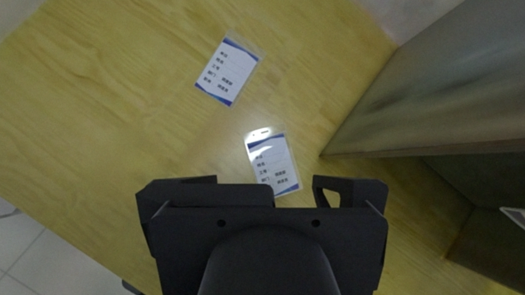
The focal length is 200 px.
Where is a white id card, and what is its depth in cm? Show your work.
Position in the image: (279, 163)
Edges: (263, 128), (282, 195)
Size in the image = √((282 − 263)² + (195 − 128)²) = 70 px
Real size ≈ 11.8 cm
Distance from the camera = focal length × real size / size in the image = 200 × 11.8 / 70 = 33.7 cm
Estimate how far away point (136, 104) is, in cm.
32.3
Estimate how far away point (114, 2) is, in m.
0.325
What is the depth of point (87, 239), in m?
0.306
